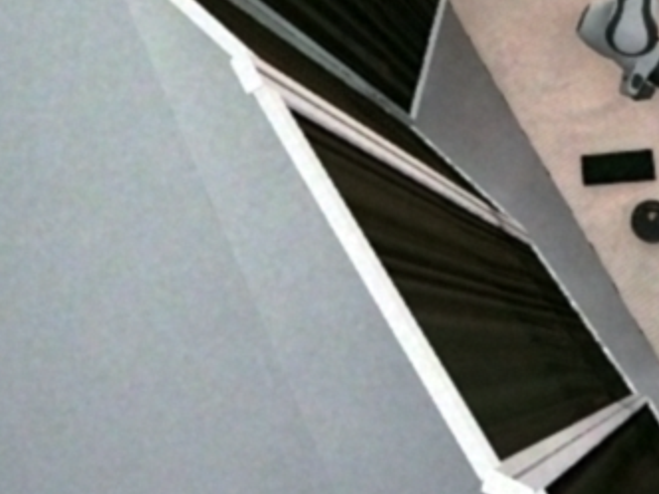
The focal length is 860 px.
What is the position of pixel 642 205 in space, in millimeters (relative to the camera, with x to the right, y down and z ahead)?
(654, -82, 1743)

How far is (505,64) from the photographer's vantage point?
6.435 ft

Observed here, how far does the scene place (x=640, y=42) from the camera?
4.973ft

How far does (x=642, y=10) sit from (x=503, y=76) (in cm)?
50.5

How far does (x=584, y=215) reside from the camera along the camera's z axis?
1848 mm

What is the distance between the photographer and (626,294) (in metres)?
1.795

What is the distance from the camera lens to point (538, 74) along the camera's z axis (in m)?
1.925

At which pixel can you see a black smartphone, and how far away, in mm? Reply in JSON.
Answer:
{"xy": [598, 167], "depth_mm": 1838}

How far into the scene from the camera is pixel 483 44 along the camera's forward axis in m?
1.989

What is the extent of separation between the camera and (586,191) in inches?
72.91

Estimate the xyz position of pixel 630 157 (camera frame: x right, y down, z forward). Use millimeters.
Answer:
(656, -190, 1811)

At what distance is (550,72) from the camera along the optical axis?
1914mm
